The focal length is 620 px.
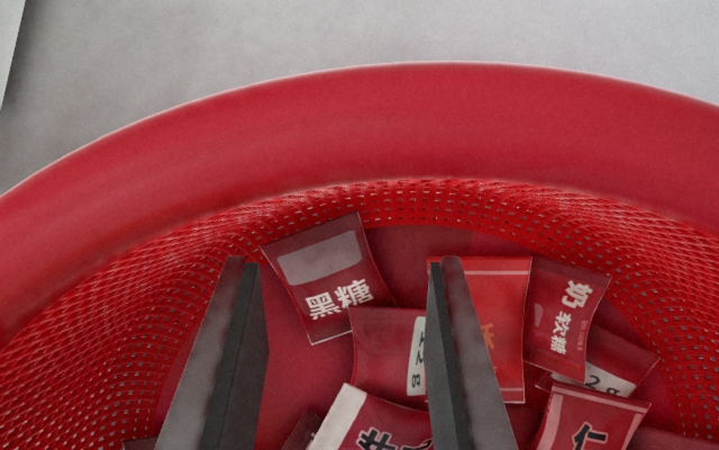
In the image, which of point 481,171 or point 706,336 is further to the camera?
point 706,336

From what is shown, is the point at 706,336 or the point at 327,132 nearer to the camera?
the point at 327,132

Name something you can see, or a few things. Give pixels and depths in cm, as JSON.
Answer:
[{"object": "small red candy", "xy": [569, 304], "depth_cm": 23.4}, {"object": "maroon candy", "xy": [347, 266], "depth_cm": 23.4}]

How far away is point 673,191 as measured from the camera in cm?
12.0

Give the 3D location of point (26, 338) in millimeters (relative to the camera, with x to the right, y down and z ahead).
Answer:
(-85, 29, 159)

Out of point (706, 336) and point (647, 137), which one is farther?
point (706, 336)

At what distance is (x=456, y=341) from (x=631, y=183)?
4.6cm

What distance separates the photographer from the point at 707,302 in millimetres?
212

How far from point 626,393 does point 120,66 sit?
0.239 m

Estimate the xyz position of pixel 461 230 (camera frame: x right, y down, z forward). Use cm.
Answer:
(4.0, 0.2, 24.4)

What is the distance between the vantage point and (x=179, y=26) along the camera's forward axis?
0.239 meters

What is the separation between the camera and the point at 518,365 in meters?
0.247

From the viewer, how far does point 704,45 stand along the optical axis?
0.762 ft

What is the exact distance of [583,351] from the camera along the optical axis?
0.779 feet

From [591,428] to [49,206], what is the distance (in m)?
0.215

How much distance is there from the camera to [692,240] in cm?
15.5

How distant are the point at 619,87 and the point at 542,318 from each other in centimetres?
13.7

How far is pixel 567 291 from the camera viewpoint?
0.236m
